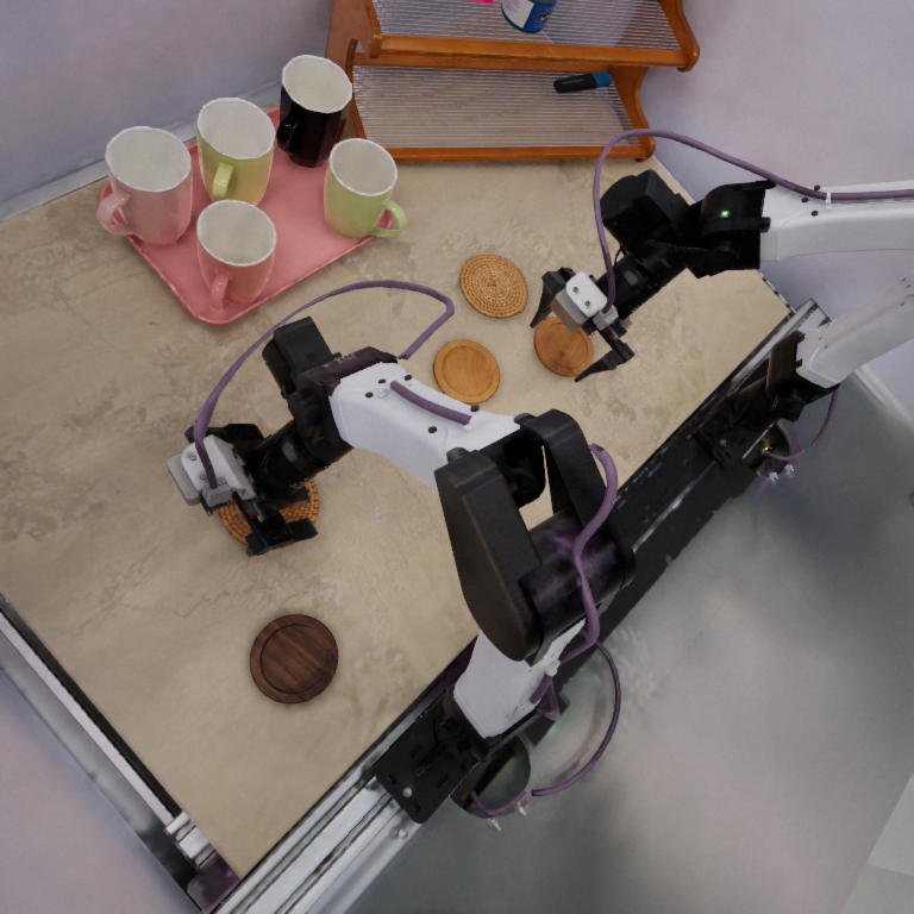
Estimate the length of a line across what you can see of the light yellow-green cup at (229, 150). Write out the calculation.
Actual size ≈ 8.3 cm
Edges: (197, 148), (273, 153)
Size in the image = sqrt((273 - 197)^2 + (153 - 148)^2) = 76 px
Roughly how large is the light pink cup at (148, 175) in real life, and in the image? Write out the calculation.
Actual size ≈ 12.2 cm
Edges: (140, 239), (155, 127)
Size in the image = sqrt((155 - 140)^2 + (239 - 127)^2) = 113 px
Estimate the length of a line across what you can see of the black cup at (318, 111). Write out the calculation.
Actual size ≈ 8.1 cm
Edges: (279, 108), (347, 114)
Size in the image = sqrt((347 - 279)^2 + (114 - 108)^2) = 68 px
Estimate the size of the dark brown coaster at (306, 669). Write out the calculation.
Actual size ≈ 9.0 cm
Edges: (293, 614), (293, 704)
Size in the image = 704 - 614 = 90 px
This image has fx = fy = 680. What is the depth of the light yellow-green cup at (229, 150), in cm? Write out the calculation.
Depth = focal length * actual size / size in the image = 680 * 8.3 / 76 = 74.3 cm
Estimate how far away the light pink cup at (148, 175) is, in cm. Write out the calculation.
Depth = focal length * actual size / size in the image = 680 * 12.2 / 113 = 73.4 cm
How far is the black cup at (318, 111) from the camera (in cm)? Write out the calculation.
Depth = focal length * actual size / size in the image = 680 * 8.1 / 68 = 81.0 cm
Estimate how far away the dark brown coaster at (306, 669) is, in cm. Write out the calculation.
Depth = focal length * actual size / size in the image = 680 * 9.0 / 90 = 68.0 cm
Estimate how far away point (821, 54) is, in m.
0.938
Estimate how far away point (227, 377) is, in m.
0.545
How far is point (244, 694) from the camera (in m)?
0.696
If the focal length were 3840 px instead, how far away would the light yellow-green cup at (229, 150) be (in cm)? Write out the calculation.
Depth = focal length * actual size / size in the image = 3840 * 8.3 / 76 = 419.4 cm
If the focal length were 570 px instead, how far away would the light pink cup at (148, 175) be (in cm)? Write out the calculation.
Depth = focal length * actual size / size in the image = 570 * 12.2 / 113 = 61.5 cm
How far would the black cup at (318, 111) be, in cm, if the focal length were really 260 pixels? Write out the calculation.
Depth = focal length * actual size / size in the image = 260 * 8.1 / 68 = 31.0 cm
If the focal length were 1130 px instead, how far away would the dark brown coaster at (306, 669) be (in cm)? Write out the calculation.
Depth = focal length * actual size / size in the image = 1130 * 9.0 / 90 = 113.0 cm
